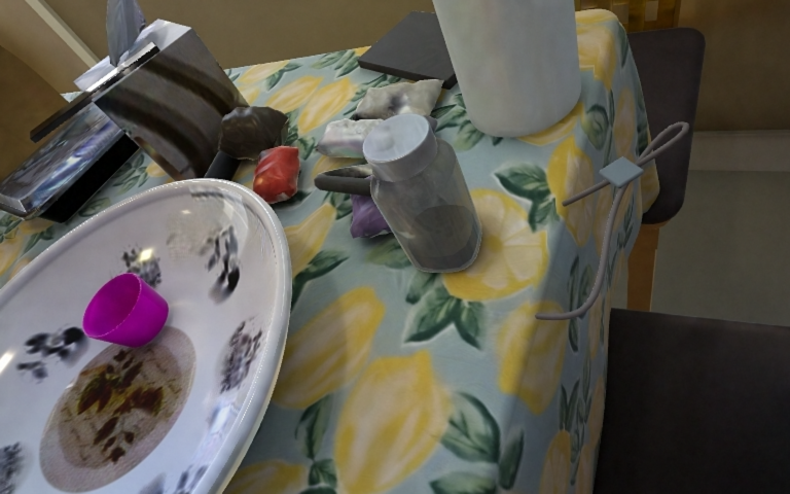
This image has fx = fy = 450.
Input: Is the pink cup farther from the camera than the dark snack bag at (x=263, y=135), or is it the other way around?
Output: The dark snack bag.
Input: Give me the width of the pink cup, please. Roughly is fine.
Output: 6 cm.
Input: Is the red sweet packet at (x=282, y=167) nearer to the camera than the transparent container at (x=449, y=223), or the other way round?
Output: The transparent container.
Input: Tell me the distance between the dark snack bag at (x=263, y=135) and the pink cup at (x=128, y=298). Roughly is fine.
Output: 20 cm.
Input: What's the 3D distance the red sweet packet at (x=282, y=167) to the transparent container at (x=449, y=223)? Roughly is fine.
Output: 21 cm.
